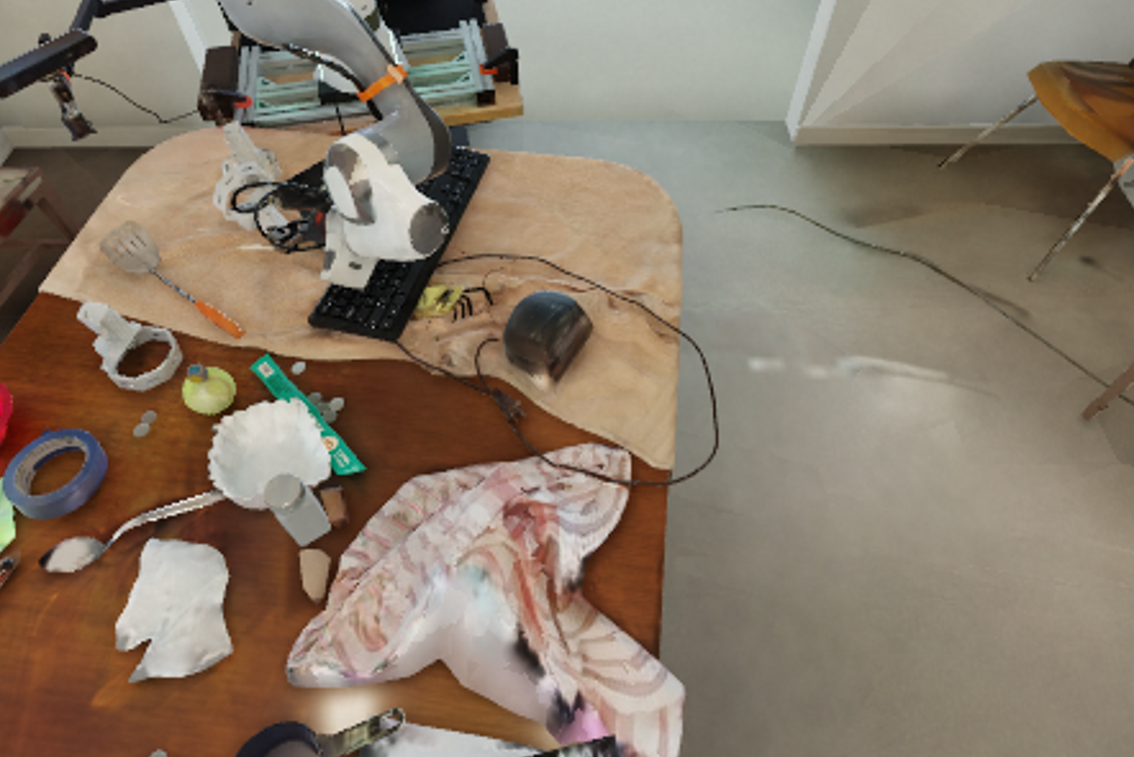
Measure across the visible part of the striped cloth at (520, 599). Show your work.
Actual span ≈ 30.8 cm
Edge pixels: (490, 697), (569, 447)
Span in pixels = √((569 - 490)² + (697 - 447)²) = 262 px
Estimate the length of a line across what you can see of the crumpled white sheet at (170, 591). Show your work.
Actual span ≈ 15.5 cm
Edge pixels: (167, 541), (176, 677)
Span in pixels = √((176 - 167)² + (677 - 541)²) = 136 px
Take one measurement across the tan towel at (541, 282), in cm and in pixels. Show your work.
Actual span ≈ 40.7 cm
Edge pixels: (449, 246), (679, 336)
Span in pixels = √((679 - 449)² + (336 - 246)²) = 247 px
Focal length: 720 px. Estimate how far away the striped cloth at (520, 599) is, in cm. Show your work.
Depth = focal length × actual span / span in pixels = 720 × 30.8 / 262 = 84.6 cm
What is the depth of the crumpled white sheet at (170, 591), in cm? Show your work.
Depth = focal length × actual span / span in pixels = 720 × 15.5 / 136 = 82.1 cm
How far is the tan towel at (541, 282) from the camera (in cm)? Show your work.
Depth = focal length × actual span / span in pixels = 720 × 40.7 / 247 = 118.6 cm
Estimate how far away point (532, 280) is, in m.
1.112
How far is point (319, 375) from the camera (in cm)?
104.6
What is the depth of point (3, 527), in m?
0.892
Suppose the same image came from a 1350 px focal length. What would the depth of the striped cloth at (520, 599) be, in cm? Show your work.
Depth = focal length × actual span / span in pixels = 1350 × 30.8 / 262 = 158.7 cm
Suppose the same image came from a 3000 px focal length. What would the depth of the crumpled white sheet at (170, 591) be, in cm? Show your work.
Depth = focal length × actual span / span in pixels = 3000 × 15.5 / 136 = 341.9 cm
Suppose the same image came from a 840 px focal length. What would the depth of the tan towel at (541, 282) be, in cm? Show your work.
Depth = focal length × actual span / span in pixels = 840 × 40.7 / 247 = 138.4 cm
